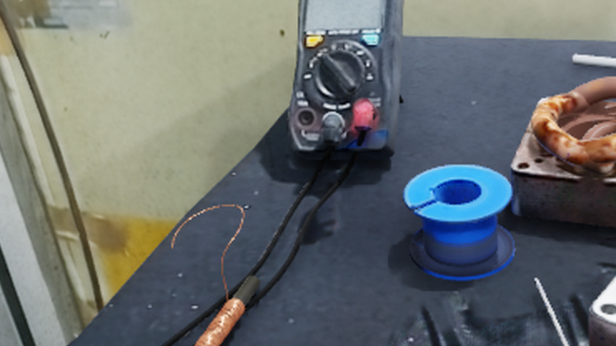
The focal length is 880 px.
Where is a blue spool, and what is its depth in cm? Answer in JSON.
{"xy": [473, 203], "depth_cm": 41.2}
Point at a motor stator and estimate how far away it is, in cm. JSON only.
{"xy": [560, 162], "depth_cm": 43.2}
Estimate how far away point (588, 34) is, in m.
0.630
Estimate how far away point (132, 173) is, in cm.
91.9
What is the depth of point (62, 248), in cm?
103.5
